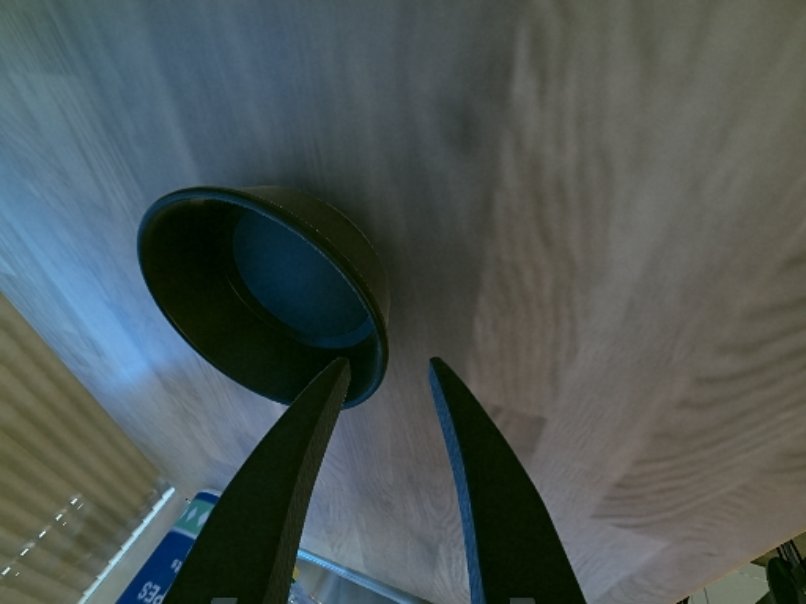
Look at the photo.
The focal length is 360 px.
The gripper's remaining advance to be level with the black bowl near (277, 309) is 6.7 cm.
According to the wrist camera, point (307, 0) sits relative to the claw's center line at 13.2 cm up.
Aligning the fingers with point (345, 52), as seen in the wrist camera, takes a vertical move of 11.7 cm up.
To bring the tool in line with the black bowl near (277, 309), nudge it left.
